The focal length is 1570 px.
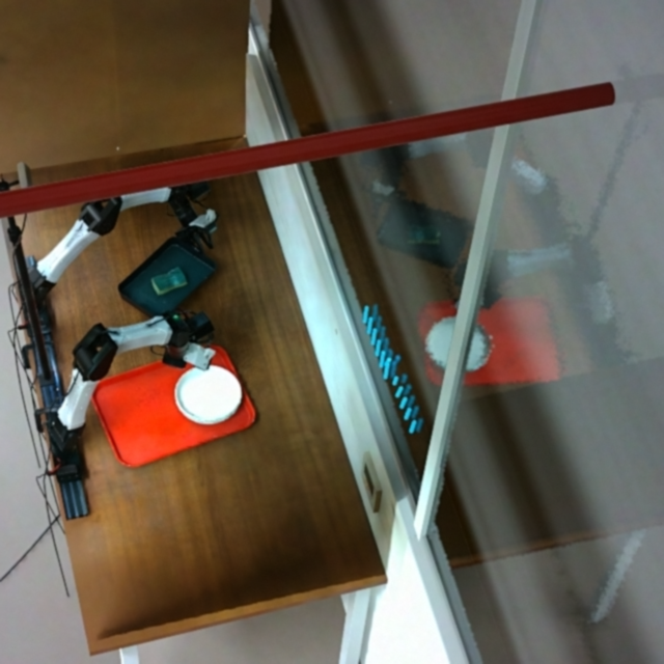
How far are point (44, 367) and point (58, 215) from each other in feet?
2.073

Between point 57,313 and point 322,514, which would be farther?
point 57,313

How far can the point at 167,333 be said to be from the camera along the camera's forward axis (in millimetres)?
4129

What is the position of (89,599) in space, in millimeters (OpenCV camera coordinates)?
(-634, 699, 4105)

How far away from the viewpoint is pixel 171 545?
4.207 metres

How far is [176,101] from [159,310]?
694 millimetres

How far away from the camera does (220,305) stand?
183.75 inches

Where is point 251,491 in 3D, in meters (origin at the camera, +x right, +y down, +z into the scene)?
(-0.221, 0.438, 4.314)

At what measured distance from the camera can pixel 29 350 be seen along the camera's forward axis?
4.540 metres

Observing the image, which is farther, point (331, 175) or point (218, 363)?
point (218, 363)

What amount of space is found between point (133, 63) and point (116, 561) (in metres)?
1.502

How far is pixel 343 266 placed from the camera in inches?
163.97

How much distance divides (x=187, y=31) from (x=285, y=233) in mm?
663

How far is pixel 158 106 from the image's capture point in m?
4.861

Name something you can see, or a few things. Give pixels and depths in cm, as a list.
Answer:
- white plate [223,387]: 448.0 cm
- green sponge [173,275]: 468.5 cm

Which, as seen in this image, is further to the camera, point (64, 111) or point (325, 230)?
point (64, 111)

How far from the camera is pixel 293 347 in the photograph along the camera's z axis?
459.6 cm

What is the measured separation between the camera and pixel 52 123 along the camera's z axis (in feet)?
15.758
